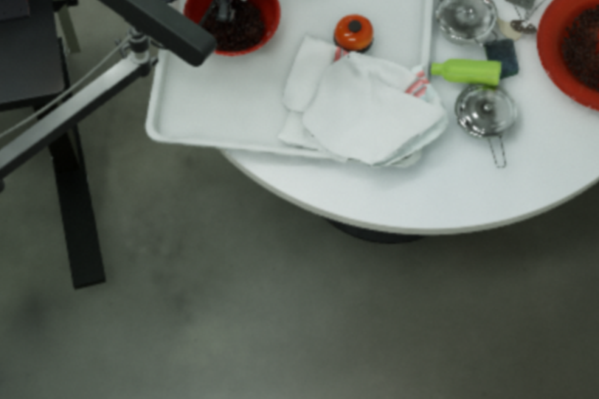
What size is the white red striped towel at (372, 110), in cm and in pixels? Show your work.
True size ≈ 21.8 cm
Opposite edges: (313, 100), (446, 124)
Apparent size = sqrt((446 - 313)^2 + (124 - 100)^2) = 135 px
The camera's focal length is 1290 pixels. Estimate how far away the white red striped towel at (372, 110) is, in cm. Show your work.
Distance = focal length * true size / apparent size = 1290 * 21.8 / 135 = 208.3 cm
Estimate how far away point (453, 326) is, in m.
2.72
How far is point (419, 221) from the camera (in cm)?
205.4
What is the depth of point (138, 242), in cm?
284.4
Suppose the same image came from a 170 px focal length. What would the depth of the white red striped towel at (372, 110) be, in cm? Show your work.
Distance = focal length * true size / apparent size = 170 * 21.8 / 135 = 27.5 cm
